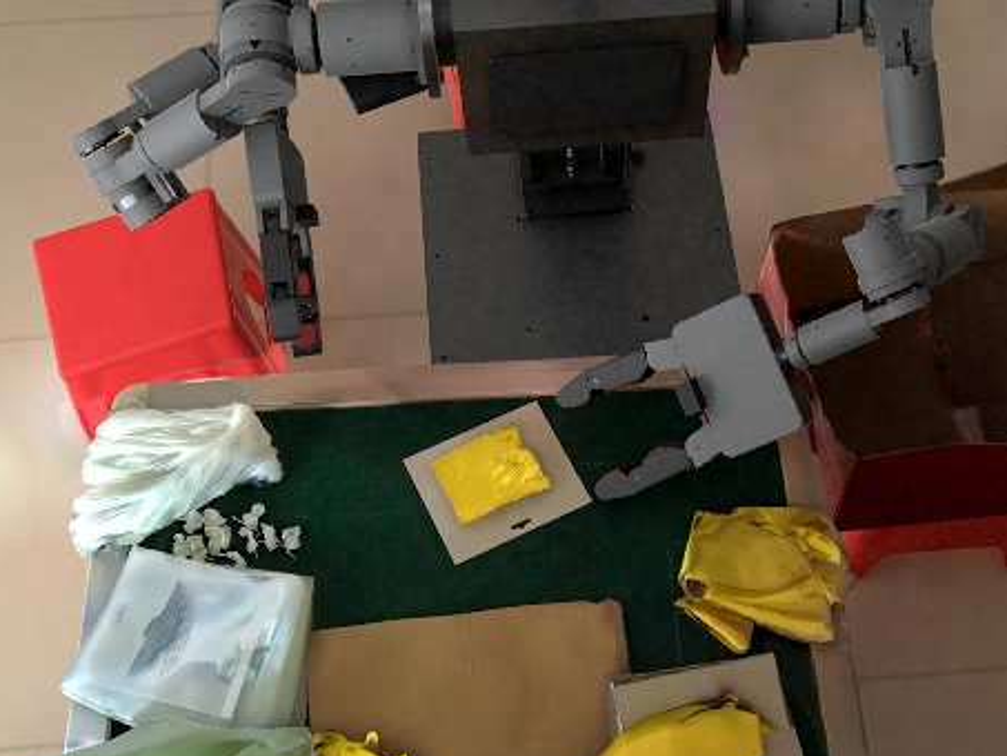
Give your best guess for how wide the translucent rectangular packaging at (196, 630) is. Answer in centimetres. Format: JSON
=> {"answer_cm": 19}
